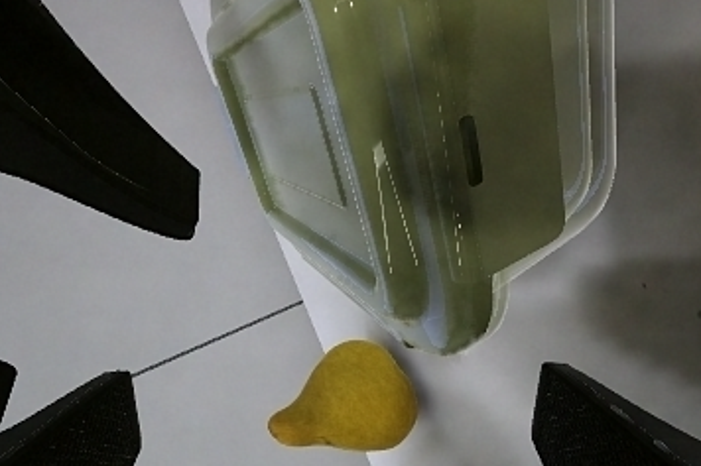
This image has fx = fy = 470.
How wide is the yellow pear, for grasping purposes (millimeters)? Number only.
68
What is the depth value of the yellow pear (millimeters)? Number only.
283
